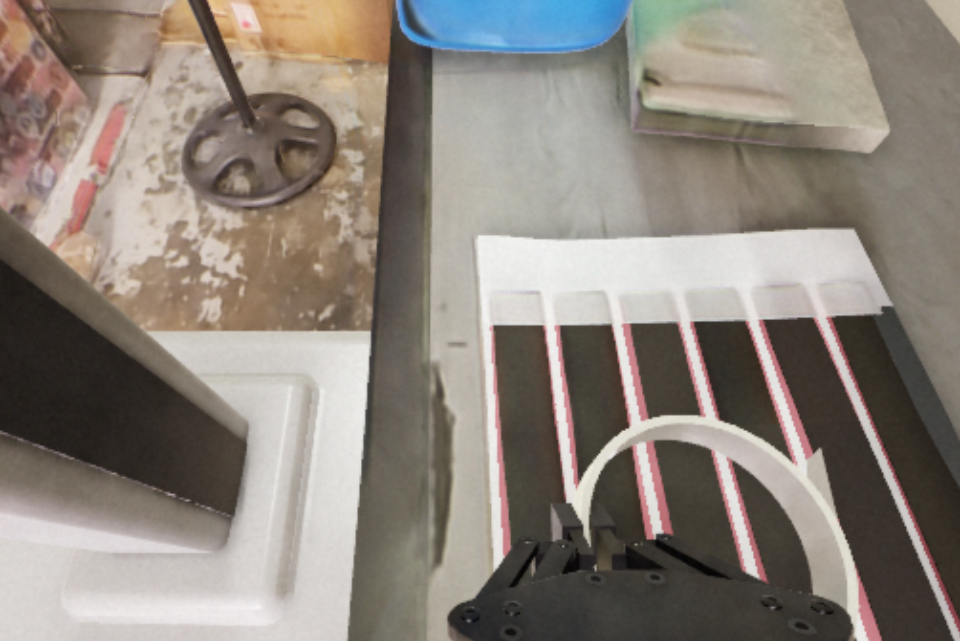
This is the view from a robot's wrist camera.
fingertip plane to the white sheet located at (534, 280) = 104 millimeters
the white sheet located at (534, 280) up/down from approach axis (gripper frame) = up 85 millimeters
